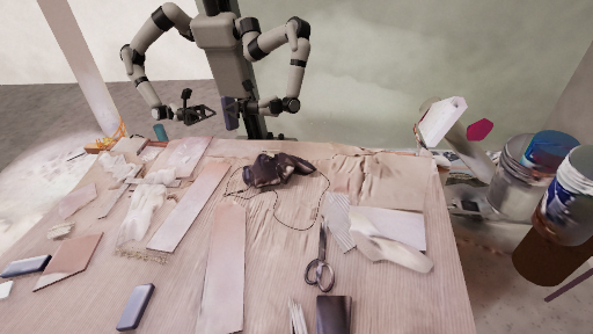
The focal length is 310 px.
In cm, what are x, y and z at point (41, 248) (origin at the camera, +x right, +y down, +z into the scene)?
(-96.6, 30.9, 117.0)

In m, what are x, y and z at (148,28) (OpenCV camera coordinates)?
(-0.627, -0.588, 1.314)

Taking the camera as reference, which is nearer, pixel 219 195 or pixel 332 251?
pixel 332 251

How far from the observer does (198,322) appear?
86.3 centimetres

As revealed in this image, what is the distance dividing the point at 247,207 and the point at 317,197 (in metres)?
0.269

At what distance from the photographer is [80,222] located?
124.7cm

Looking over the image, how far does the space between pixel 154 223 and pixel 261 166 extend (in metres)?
0.458

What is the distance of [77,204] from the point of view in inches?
51.69

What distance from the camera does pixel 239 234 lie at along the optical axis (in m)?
1.063

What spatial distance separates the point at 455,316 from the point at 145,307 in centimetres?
87.8

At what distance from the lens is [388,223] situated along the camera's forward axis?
1036mm

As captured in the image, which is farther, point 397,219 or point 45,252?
point 45,252

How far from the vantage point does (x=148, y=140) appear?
165.2 cm

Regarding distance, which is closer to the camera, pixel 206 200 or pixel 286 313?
pixel 286 313

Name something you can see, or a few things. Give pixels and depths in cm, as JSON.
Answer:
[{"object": "pale pink board", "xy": [225, 276], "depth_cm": 95.6}, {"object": "long pinkish board", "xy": [200, 195], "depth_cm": 123.2}]

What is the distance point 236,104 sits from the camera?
3.911 feet

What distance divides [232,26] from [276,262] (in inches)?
39.20

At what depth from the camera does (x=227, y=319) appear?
0.861 metres
